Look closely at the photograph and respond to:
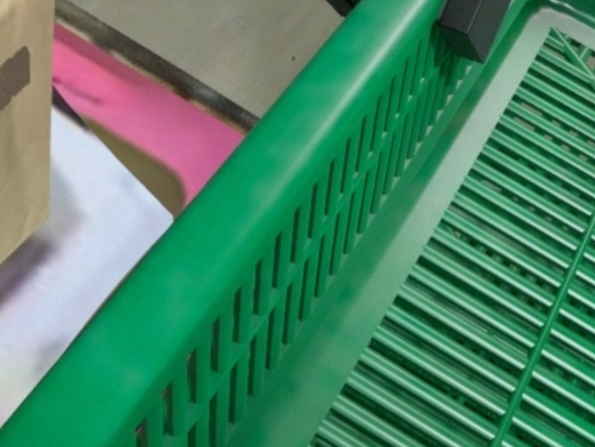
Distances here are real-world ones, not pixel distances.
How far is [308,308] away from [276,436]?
25mm

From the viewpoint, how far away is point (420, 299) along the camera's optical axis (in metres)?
0.25

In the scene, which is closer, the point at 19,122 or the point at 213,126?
the point at 19,122

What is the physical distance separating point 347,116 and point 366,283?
0.201 feet

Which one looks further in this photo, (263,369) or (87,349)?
(263,369)

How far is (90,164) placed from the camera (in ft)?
0.97

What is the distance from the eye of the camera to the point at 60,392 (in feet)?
0.49

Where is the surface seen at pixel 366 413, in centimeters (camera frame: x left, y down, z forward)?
(-1.4, 3.8, 22.8)

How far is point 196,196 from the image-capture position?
0.18 m

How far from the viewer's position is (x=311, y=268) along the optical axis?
0.696 ft

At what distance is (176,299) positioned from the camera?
163 mm

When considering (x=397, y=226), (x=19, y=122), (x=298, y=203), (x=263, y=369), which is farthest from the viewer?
(x=397, y=226)

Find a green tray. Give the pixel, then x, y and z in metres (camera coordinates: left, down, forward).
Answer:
[369, 213], at (-0.015, -0.002, 0.240)

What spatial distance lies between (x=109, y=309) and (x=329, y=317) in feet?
0.28

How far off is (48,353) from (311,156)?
0.11 m

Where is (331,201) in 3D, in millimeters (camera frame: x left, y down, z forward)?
(-6, -4, 207)

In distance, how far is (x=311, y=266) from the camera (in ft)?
0.69

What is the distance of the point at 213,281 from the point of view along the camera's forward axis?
0.17 meters
